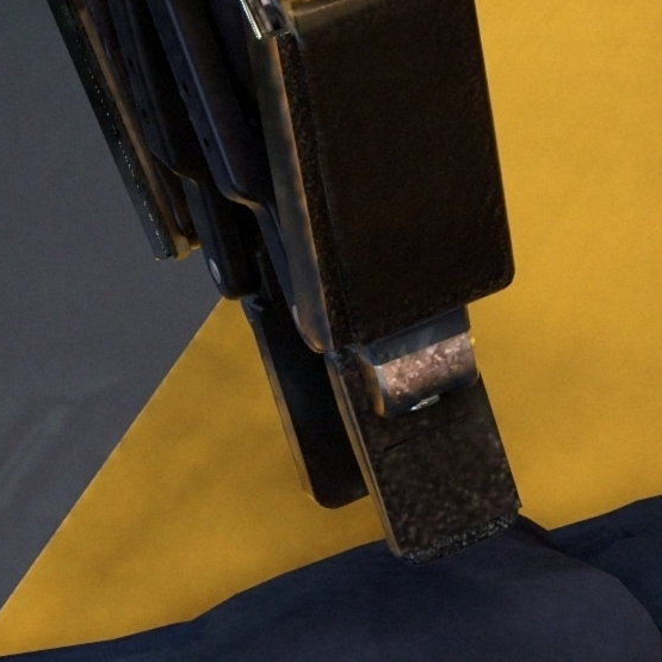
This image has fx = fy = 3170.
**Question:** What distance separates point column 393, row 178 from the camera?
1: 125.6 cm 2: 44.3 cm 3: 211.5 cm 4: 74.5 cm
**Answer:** 2

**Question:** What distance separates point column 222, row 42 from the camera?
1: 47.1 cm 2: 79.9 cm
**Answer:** 1

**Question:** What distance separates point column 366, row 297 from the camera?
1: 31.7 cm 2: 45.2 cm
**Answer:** 2

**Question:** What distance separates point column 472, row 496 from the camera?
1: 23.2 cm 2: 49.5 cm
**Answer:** 2

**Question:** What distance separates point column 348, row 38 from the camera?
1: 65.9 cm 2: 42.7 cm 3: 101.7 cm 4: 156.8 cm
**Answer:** 2

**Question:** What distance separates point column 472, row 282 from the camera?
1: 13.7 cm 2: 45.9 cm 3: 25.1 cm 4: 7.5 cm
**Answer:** 2

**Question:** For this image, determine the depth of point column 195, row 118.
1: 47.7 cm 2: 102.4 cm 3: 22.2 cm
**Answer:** 1

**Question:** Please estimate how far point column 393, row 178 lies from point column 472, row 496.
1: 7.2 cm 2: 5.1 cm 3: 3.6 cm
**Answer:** 1

